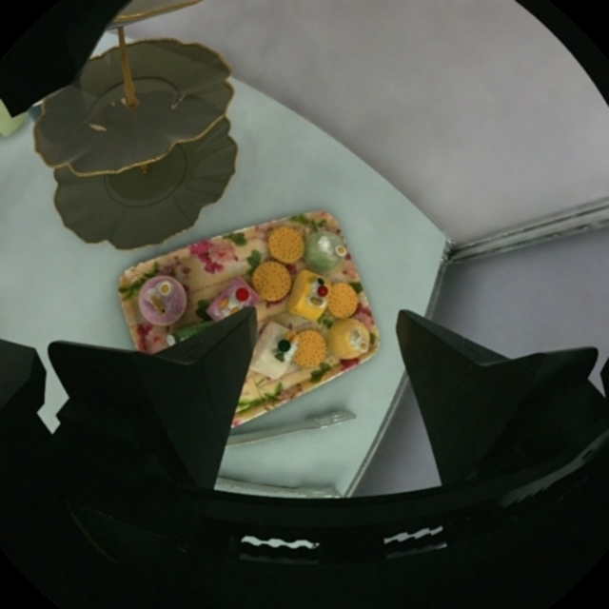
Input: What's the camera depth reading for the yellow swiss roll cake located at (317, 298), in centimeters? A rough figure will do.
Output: About 30 centimetres.
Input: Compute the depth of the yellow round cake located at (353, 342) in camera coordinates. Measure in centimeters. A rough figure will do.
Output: About 33 centimetres.
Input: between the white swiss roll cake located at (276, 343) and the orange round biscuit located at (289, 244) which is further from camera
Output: The orange round biscuit.
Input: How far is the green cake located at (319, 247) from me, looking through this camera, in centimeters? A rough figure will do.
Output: About 33 centimetres.
